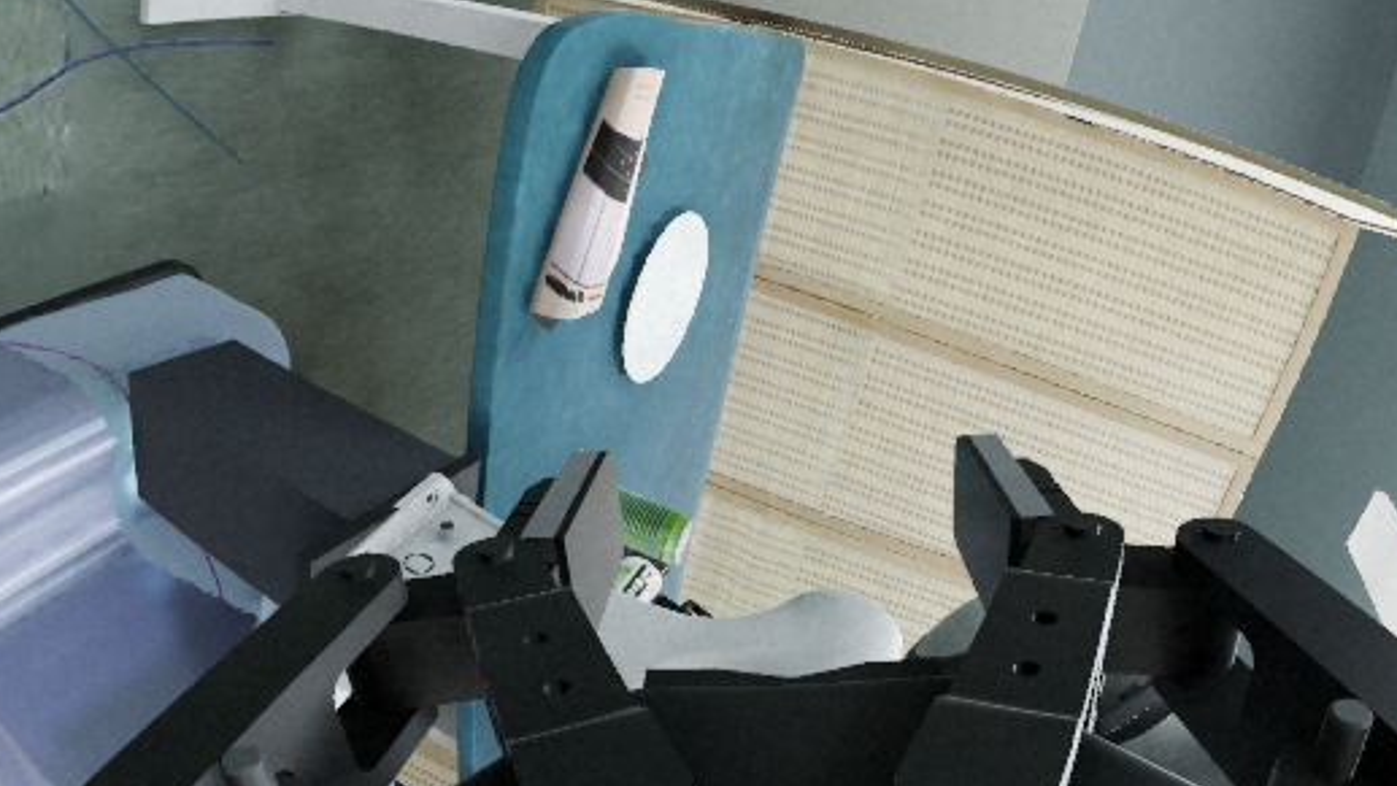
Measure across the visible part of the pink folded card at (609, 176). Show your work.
Actual span ~ 22.2 cm
Opposite edges: (560, 318), (647, 68)
Apparent span = sqrt((647 - 560)**2 + (318 - 68)**2) = 265 px
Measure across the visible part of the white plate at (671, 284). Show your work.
Actual span ~ 20.1 cm
Opposite edges: (637, 380), (693, 213)
Apparent span = sqrt((693 - 637)**2 + (380 - 213)**2) = 176 px
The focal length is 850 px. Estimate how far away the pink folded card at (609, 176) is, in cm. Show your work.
Depth = focal length * actual span / apparent span = 850 * 22.2 / 265 = 71.2 cm
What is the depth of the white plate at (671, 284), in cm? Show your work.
Depth = focal length * actual span / apparent span = 850 * 20.1 / 176 = 97.1 cm
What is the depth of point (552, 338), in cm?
76.9
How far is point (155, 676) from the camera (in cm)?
56.8
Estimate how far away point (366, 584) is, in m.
0.097
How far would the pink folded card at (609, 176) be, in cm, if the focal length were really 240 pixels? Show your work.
Depth = focal length * actual span / apparent span = 240 * 22.2 / 265 = 20.1 cm
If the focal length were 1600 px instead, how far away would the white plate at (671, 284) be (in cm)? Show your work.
Depth = focal length * actual span / apparent span = 1600 * 20.1 / 176 = 182.7 cm
